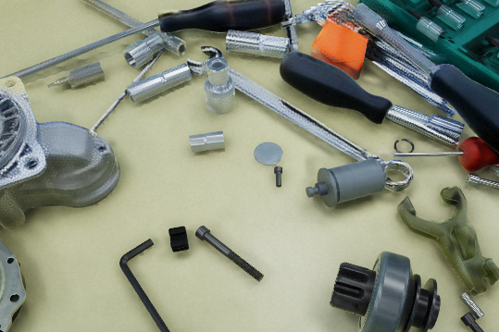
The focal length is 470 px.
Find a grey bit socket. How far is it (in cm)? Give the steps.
Position in the image: (73, 74)
Endpoints: (47, 86), (101, 69)
Size in pixels = sqrt((101 - 47)^2 + (86 - 69)^2) = 57 px
Real size: about 4.4 cm
Depth = focal length * real size / size in pixels = 470 * 4.4 / 57 = 36.3 cm
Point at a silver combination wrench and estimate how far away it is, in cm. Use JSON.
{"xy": [250, 85], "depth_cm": 36.2}
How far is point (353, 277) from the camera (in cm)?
24.8
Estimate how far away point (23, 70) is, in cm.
36.9
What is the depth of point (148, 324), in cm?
27.2
